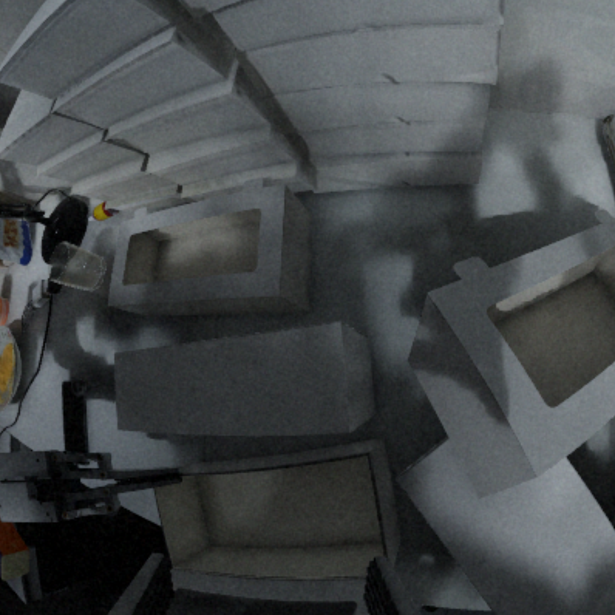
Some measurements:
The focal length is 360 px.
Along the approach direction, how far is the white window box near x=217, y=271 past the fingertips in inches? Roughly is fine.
The white window box near x=217, y=271 is 10 inches ahead.
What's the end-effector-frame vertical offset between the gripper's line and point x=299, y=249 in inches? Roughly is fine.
Offset is 7 inches up.
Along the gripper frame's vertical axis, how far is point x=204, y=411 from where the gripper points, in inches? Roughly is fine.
The up/down offset of point x=204, y=411 from the tool axis, in the gripper's frame, is 1 inch up.
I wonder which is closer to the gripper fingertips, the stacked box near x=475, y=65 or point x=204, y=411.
Point x=204, y=411 — that one's closer.
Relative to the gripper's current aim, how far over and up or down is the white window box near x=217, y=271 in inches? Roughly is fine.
Move the gripper 2 inches left and 6 inches up.
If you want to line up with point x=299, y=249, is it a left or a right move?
That's right.
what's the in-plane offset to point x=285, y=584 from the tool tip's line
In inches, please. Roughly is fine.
That's 0 inches right and 6 inches down.
